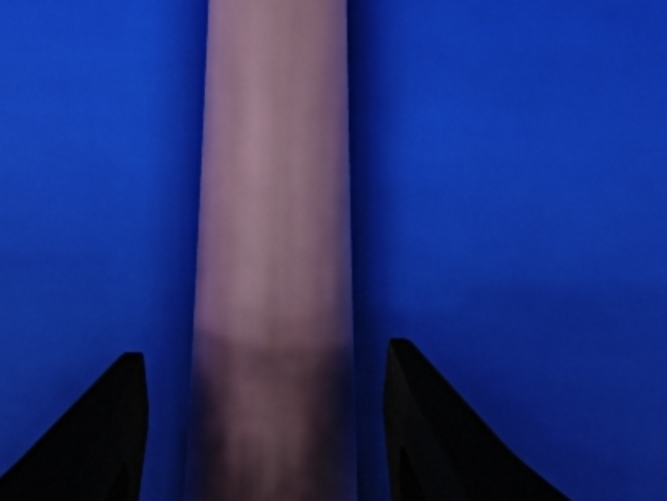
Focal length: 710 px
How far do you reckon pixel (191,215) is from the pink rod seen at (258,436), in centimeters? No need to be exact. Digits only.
4
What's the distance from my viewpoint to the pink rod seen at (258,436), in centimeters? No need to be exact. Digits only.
11
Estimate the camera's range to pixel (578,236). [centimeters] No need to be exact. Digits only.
14
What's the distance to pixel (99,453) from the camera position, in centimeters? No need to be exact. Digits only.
9
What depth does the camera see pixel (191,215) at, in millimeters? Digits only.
137
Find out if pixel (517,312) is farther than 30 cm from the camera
No
